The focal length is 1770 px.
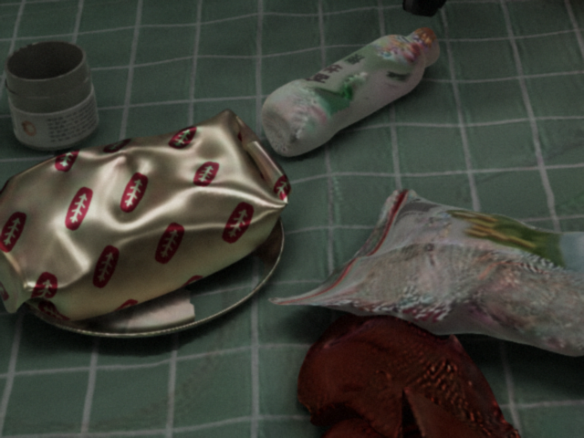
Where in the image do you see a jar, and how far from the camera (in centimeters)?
[40, 71], 101.0 centimeters

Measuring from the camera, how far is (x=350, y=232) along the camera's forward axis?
0.899 metres

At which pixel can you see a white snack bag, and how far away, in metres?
[510,264], 0.788 metres

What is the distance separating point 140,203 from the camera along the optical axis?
849mm

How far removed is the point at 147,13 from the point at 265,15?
0.078 metres

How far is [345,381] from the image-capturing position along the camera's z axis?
0.782m

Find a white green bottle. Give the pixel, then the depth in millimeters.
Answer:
(325, 96), 957 millimeters

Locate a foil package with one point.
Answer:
[135,194]

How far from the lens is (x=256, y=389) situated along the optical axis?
2.628ft

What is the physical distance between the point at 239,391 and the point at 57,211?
12.6 centimetres

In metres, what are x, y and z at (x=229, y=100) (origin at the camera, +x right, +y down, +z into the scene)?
(-0.036, -0.068, 1.021)

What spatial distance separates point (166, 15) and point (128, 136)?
146 mm

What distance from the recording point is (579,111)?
3.228ft

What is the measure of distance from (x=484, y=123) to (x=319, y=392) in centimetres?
25.4

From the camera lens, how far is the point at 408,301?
79.6 cm

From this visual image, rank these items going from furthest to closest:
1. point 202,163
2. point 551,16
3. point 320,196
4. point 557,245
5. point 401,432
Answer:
point 551,16 → point 320,196 → point 202,163 → point 557,245 → point 401,432

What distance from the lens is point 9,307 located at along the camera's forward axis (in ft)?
2.756

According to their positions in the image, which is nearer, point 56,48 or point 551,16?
point 56,48

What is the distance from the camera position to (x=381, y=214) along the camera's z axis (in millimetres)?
885

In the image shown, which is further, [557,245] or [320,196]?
[320,196]

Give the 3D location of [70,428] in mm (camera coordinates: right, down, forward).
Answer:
(-99, 94, 794)
